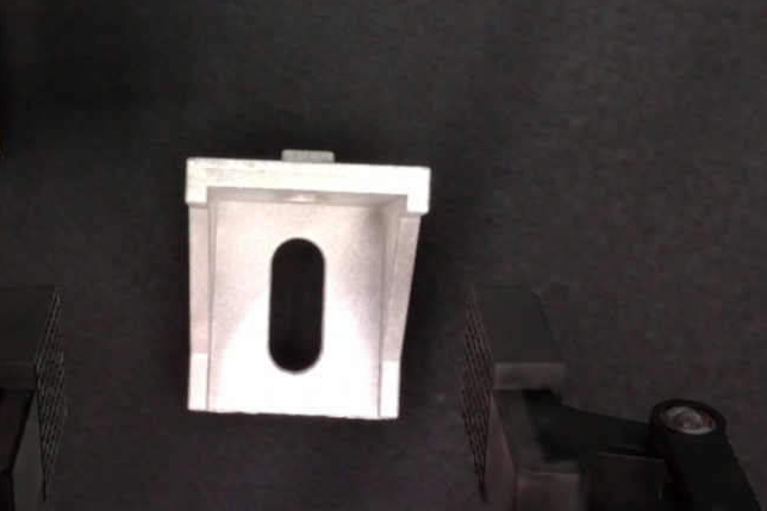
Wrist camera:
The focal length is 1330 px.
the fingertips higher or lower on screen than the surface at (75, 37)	Lower.
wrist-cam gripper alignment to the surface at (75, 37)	1.3 inches left, then 0.6 inches up.
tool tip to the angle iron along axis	2.7 inches.
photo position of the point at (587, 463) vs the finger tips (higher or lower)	Lower.
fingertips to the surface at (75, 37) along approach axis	3.4 inches.
